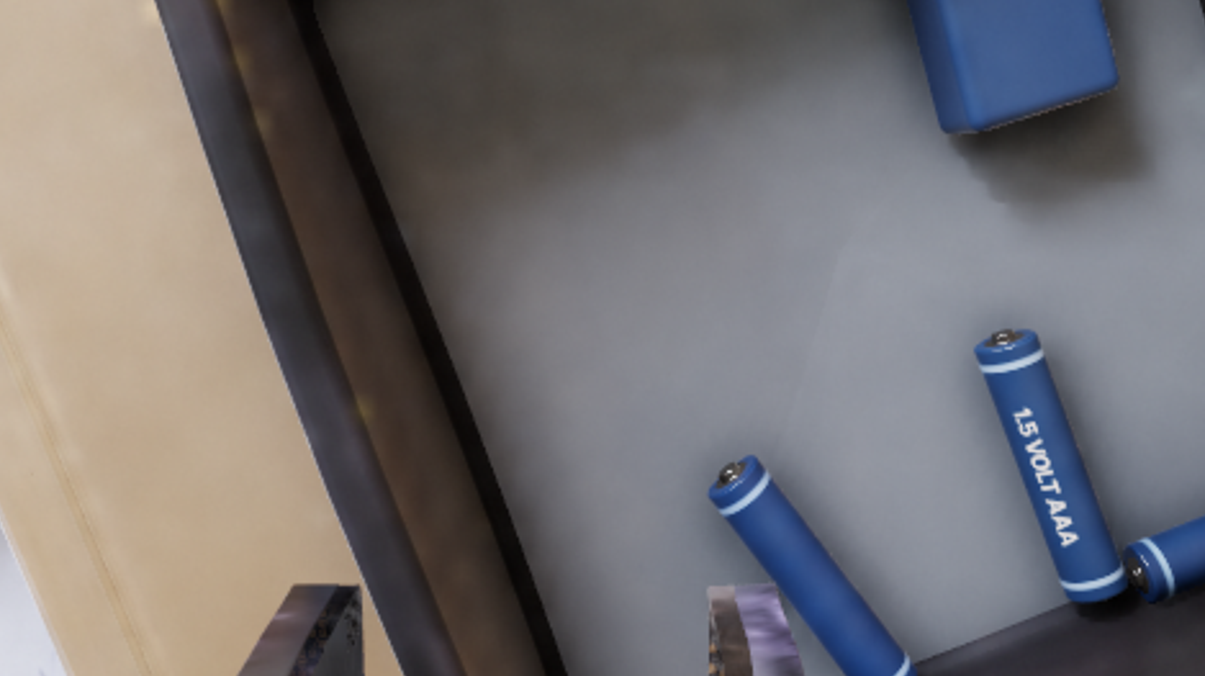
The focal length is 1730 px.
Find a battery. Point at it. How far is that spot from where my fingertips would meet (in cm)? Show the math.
Where the fingertips would meet: at (533, 672), depth ≈ 18.2 cm
Battery: at (1044, 445), depth ≈ 27.7 cm
Forward = object depth - fingertip depth = 27.7 - 18.2 = 9.5 cm
Right of the fingertips ≈ 7.8 cm
Down from the fingertips ≈ -1.7 cm
Total distance = √(forward² + right² + down²) = √(9.5² + 7.8² + (-1.7)²) = 12.4 cm
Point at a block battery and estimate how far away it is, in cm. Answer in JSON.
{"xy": [1003, 65], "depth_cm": 26.4}
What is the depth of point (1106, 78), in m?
0.266
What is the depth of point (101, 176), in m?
0.267
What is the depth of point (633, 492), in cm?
28.1
